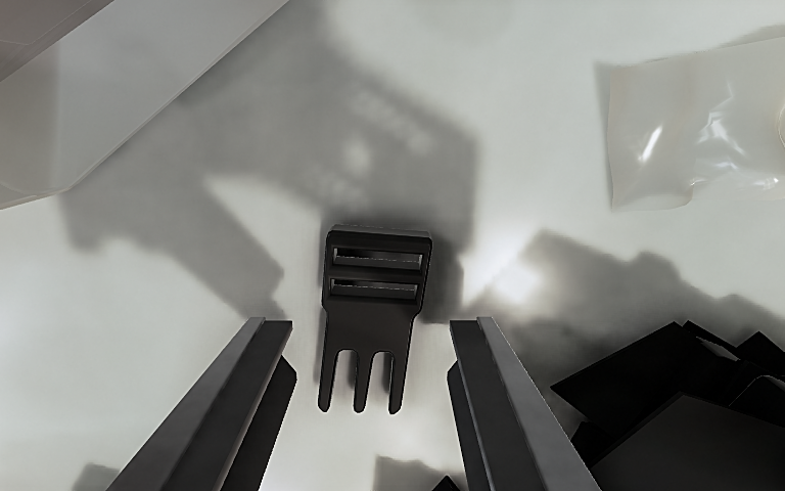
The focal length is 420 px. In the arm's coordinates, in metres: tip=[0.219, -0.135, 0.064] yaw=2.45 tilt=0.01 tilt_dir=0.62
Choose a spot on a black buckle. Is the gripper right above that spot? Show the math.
Black buckle: at (369, 324)
Spot straight below the gripper: (373, 333)
Offset right in the picture ≈ -0.001 m
Offset up in the picture ≈ 0.003 m
Picture right, in the arm's axes = (cos(yaw), sin(yaw)) = (cos(2.45), sin(2.45)) = (-0.770, 0.638)
Picture up, in the arm's axes = (-sin(yaw), cos(yaw)) = (-0.638, -0.770)
Move = offset right * picture right + offset up * picture up = -0.001 * (-0.770, 0.638) + 0.003 * (-0.638, -0.770) = (-0.001, -0.003) m
Target = tip + move = (0.219, -0.135) + (-0.001, -0.003) = (0.218, -0.138) m
Length of the move = sqrt((-0.001)^2 + (-0.003)^2) = 0.003 m
Lined up (within 0.02 m)? 0.003 < 0.02, so yes
